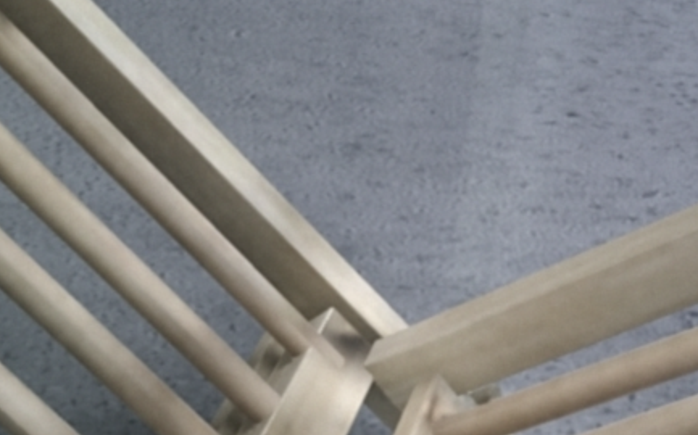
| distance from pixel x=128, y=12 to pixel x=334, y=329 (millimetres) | 250 |
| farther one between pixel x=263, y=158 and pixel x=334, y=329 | pixel x=263, y=158 |
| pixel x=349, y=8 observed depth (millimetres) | 549 |
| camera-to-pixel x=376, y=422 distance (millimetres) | 367 |
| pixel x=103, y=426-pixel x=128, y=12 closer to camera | pixel x=103, y=426 |
